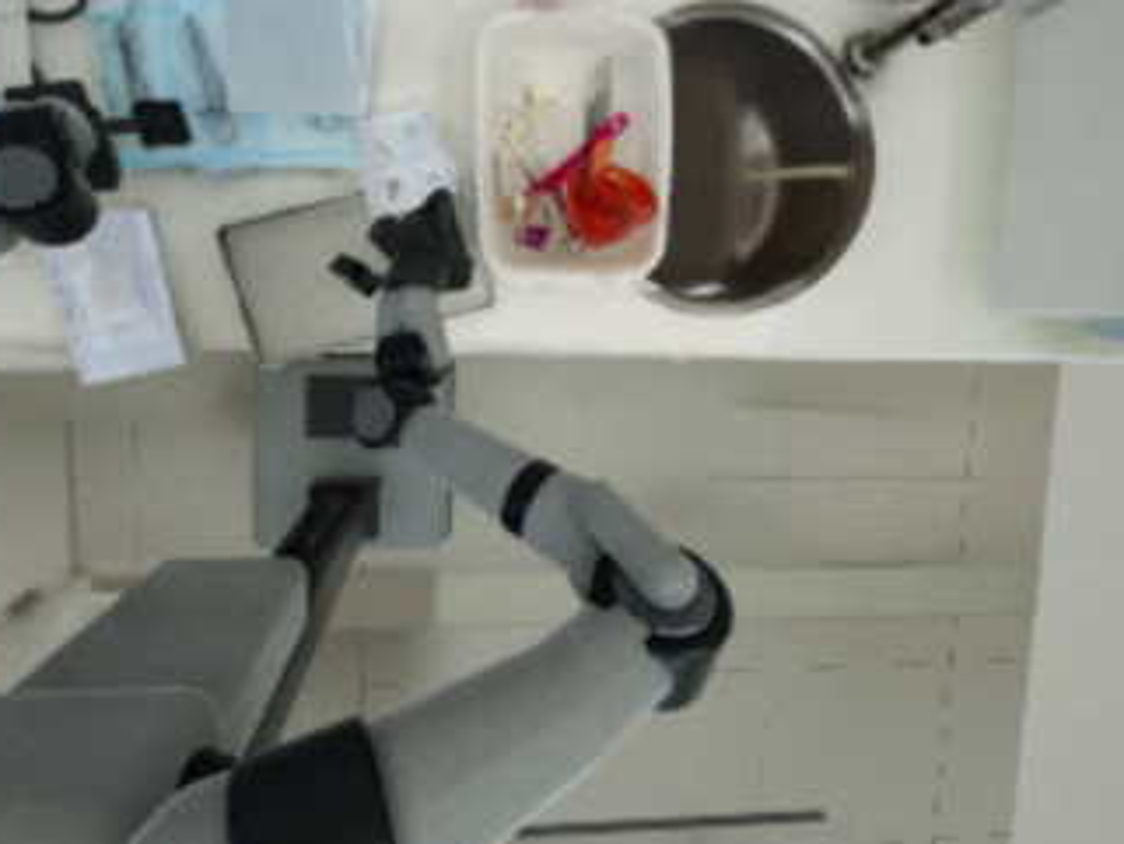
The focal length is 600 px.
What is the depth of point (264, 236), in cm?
71.8
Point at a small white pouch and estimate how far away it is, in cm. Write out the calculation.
Position in the image: (411, 155)
Endpoints: (360, 170), (447, 148)
Size in pixels = √((447 - 360)² + (170 - 148)²) = 90 px
Physical size ≈ 9.9 cm
Distance = focal length × physical size / size in pixels = 600 × 9.9 / 90 = 66.0 cm
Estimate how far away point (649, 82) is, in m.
0.70
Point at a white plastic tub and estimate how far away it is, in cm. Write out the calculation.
Position in the image: (502, 64)
Endpoints: (572, 14), (572, 283)
Size in pixels = 283 - 14 = 269 px
Physical size ≈ 30.0 cm
Distance = focal length × physical size / size in pixels = 600 × 30.0 / 269 = 66.9 cm
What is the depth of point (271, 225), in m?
0.72
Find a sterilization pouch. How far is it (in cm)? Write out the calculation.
Position in the image: (267, 43)
Endpoints: (224, 37), (370, 46)
Size in pixels = √((370 - 224)² + (46 - 37)²) = 146 px
Physical size ≈ 16.0 cm
Distance = focal length × physical size / size in pixels = 600 × 16.0 / 146 = 65.8 cm
